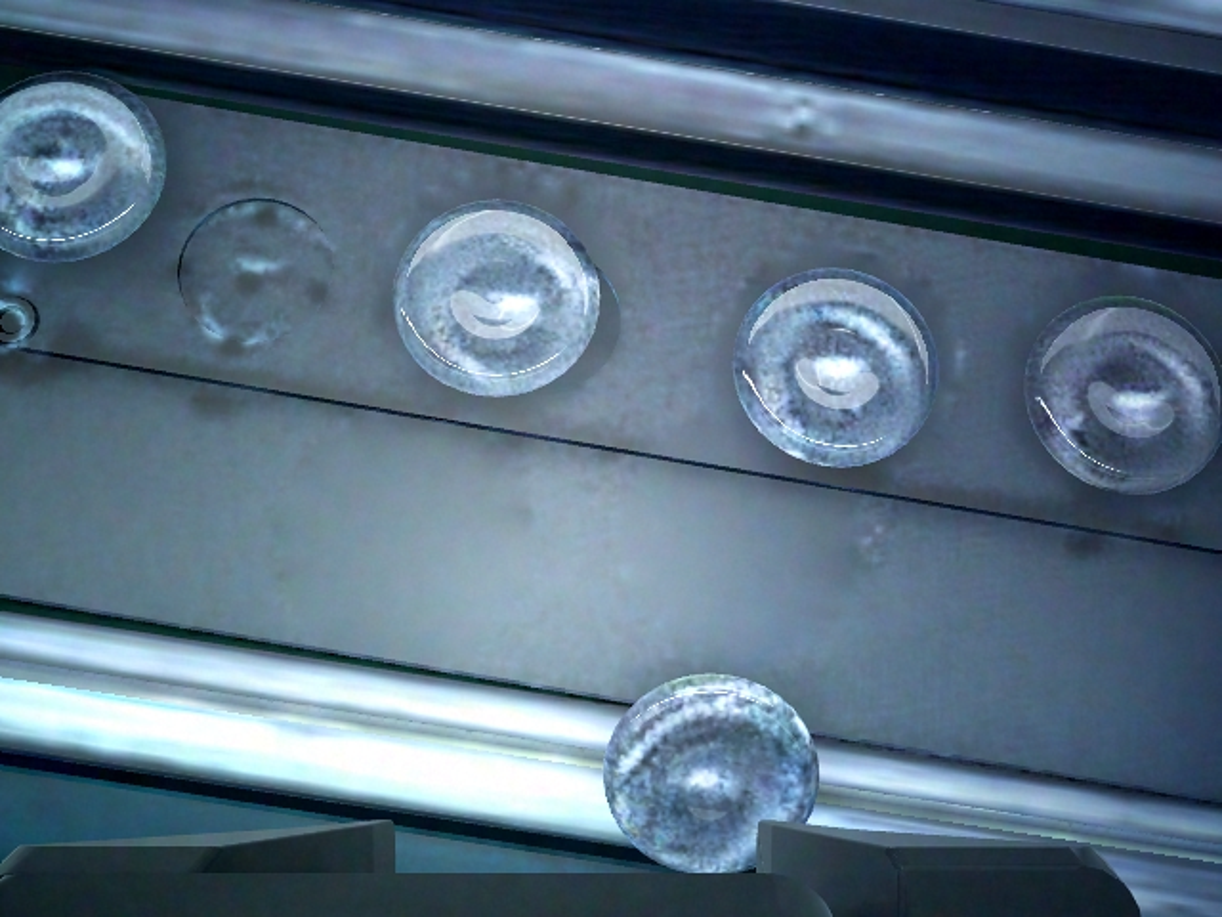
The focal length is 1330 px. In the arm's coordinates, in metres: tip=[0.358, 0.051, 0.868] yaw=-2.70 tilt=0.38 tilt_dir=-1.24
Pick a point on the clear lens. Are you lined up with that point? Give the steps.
Clear lens: at (682, 770)
Spot straight below the gripper: (553, 803)
Gap right in the image: about 0.019 m
Gap up in the image: about 0.013 m
Image right, in the arm's axes = (cos(yaw), sin(yaw)) = (cos(-2.70), sin(-2.70)) = (-0.904, -0.427)
Image up, in the arm's axes = (-sin(yaw), cos(yaw)) = (0.427, -0.904)
Move = gap right * image right + gap up * image up = 0.019 * (-0.904, -0.427) + 0.013 * (0.427, -0.904) = (-0.012, -0.020) m
Target = tip + move = (0.358, 0.051) + (-0.012, -0.020) = (0.346, 0.031) m
Length of the move = sqrt((-0.012)^2 + (-0.020)^2) = 0.023 m
Lined up (within 0.02 m)? 0.023 >= 0.02, so no
